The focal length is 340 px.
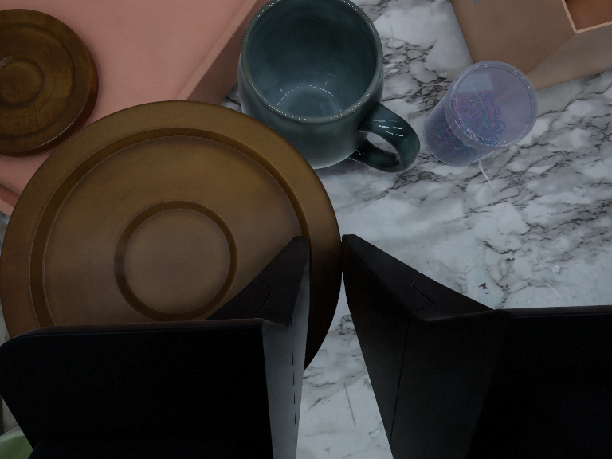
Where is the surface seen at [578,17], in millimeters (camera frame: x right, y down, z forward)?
(220, -171, 273)

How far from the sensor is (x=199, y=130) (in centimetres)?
11.6

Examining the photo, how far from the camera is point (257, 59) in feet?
0.785

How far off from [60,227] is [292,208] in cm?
7.8

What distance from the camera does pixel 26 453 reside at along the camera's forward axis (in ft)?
0.688

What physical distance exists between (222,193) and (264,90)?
18.0cm

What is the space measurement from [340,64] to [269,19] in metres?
0.073

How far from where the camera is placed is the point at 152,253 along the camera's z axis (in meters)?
0.115

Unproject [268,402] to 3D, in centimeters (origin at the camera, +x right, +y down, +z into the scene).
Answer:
(-0.4, 2.0, 3.9)

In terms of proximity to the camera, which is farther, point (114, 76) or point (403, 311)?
point (114, 76)

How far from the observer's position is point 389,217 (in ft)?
0.901

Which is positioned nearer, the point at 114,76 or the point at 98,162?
the point at 98,162

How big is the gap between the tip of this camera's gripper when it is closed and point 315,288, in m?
0.012

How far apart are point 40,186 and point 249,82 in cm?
11.7

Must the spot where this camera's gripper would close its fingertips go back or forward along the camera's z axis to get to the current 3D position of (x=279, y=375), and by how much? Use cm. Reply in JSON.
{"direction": "back", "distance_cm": 6.4}

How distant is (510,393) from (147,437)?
4.3 centimetres

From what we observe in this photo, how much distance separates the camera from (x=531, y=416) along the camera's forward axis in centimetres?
3.8

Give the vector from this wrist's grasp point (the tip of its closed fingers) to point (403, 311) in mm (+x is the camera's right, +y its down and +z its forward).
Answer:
(13, 8, -49)

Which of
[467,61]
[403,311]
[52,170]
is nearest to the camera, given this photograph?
[403,311]

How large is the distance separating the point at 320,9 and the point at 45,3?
0.222 metres

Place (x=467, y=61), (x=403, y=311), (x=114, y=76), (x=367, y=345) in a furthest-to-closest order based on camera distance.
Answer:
(x=467, y=61) → (x=114, y=76) → (x=367, y=345) → (x=403, y=311)

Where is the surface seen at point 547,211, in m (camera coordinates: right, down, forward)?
(0.199, -0.015, 0.279)

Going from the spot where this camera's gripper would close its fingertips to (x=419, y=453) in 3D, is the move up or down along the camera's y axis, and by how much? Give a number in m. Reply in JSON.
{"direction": "down", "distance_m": 0.033}

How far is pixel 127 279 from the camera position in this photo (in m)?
0.114

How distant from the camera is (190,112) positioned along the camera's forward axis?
116 millimetres

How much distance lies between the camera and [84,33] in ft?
0.861

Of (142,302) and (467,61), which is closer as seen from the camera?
(142,302)
